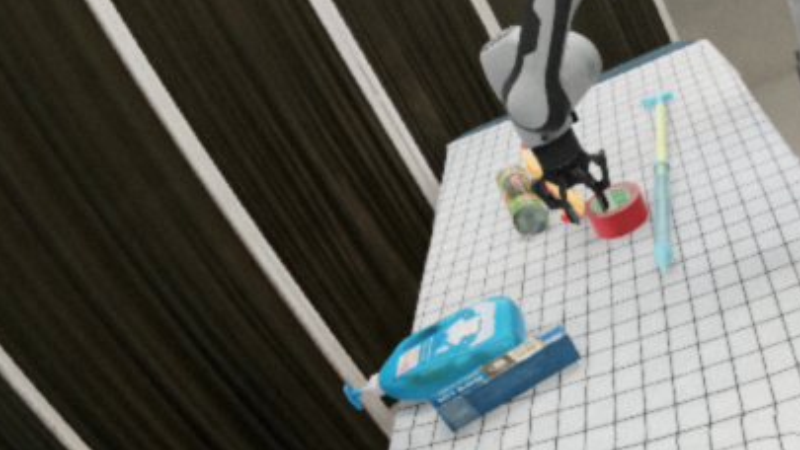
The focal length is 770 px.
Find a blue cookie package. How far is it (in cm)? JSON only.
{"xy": [496, 385], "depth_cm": 101.1}
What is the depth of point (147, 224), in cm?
111.2
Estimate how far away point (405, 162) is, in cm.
193.5
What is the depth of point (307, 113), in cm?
181.0
